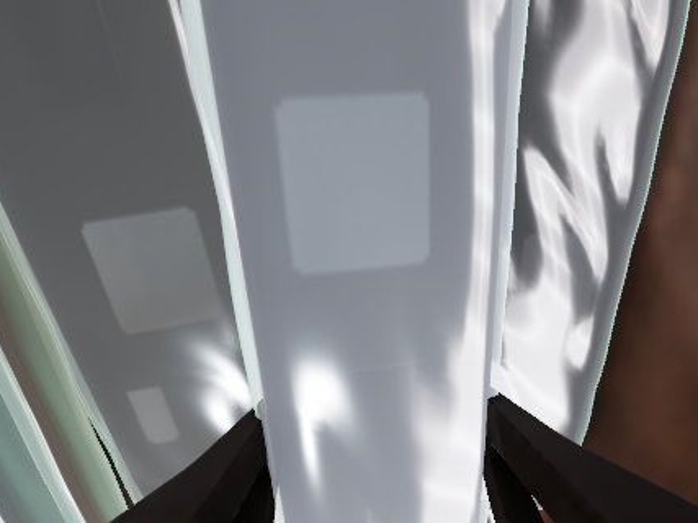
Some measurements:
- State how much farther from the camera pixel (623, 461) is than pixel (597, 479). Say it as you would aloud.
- eighty-two millimetres
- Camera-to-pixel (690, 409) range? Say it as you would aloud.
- one hundred eighteen millimetres
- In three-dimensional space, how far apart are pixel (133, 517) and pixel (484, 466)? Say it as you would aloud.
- seventy-five millimetres
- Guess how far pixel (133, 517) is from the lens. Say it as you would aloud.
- sixty-three millimetres
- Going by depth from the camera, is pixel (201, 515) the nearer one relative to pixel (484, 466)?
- yep
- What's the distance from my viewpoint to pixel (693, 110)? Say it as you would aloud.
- one hundred fourteen millimetres
